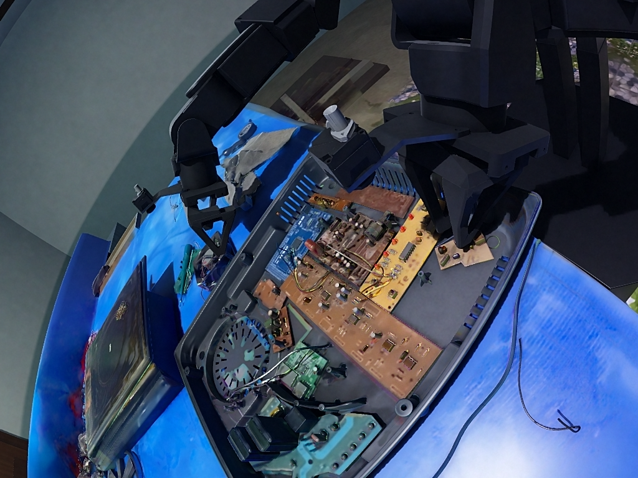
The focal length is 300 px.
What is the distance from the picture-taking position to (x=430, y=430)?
191mm

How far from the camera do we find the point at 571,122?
0.524 meters

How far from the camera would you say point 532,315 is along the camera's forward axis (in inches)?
7.33

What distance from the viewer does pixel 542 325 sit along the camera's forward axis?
0.582ft

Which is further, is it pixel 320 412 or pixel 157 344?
pixel 157 344

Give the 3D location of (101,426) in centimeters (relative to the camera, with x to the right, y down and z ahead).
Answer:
(-41.4, 35.7, 38.9)

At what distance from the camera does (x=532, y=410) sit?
15.2 centimetres

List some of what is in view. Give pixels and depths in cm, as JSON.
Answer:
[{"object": "large dark rectangular box", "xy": [133, 396], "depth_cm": 37.9}, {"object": "long brown circuit board", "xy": [320, 295], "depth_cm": 30.6}, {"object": "dark grey cable", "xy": [516, 314], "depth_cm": 19.0}, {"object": "grey rag", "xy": [234, 171], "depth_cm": 62.6}]

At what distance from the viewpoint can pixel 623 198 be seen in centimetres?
45.5

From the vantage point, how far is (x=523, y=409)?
15.6 centimetres

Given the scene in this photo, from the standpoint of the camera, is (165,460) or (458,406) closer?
(458,406)

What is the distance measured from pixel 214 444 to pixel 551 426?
30.8 centimetres

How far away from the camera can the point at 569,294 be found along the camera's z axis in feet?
0.566

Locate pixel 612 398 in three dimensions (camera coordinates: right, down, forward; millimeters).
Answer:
(202, 110, 114)

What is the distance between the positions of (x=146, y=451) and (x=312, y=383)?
40.5cm

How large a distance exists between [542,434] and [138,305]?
59.0 cm

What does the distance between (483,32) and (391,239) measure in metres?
0.219

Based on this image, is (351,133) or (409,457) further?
(409,457)
